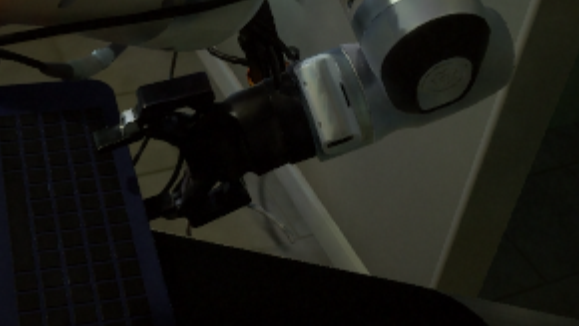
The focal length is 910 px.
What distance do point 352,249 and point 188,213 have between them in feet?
3.78

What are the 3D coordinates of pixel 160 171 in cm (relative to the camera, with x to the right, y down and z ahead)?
(-30.6, 1.9, 215.1)

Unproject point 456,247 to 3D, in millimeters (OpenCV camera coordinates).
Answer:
(289, 146, 1585)

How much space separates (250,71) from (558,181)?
1649mm

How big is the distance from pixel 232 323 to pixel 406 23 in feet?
0.84

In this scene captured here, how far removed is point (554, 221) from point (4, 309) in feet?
5.82

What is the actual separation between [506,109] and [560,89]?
0.10 m

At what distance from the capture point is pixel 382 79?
0.68 m

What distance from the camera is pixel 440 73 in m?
0.67

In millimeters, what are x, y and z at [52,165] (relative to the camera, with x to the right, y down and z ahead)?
(-198, 2, 755)

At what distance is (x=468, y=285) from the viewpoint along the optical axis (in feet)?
5.55

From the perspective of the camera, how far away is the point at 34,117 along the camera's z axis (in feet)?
2.62

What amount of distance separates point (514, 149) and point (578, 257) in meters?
0.76

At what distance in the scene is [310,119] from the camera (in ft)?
2.43

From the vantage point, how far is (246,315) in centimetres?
69.2

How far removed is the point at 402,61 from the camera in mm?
657

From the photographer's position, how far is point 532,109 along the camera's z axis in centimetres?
141.4

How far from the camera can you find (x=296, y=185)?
209.1cm
